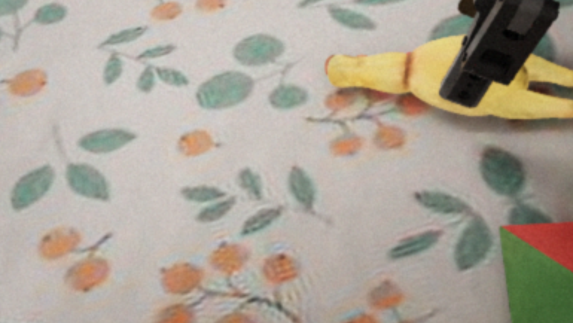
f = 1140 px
Less than 100 centimetres between the lens and point 340,93?
A: Yes
B: No

A

distance from point 340,93 to point 290,221?
A: 4.7 centimetres
B: 2.3 centimetres
C: 20.5 centimetres
D: 9.9 centimetres

D

Point 158,296 to point 234,313, how far?
A: 18.4 centimetres
B: 38.4 centimetres
C: 4.2 centimetres
D: 8.8 centimetres

C

Camera-to-point 11,170 range?
A: 36.0 centimetres
B: 121.3 centimetres
C: 66.1 centimetres
D: 222.8 centimetres

C

Determine whether point 136,14 or point 319,225 is closer to the camera.
A: point 136,14
B: point 319,225

B

Estimate depth: point 158,296.
A: 58.6 centimetres
B: 116.9 centimetres
C: 14.7 centimetres
D: 29.4 centimetres

A

Depth of point 290,221 from the viewer?
A: 30.9 centimetres
B: 61.0 centimetres
C: 120.6 centimetres

B

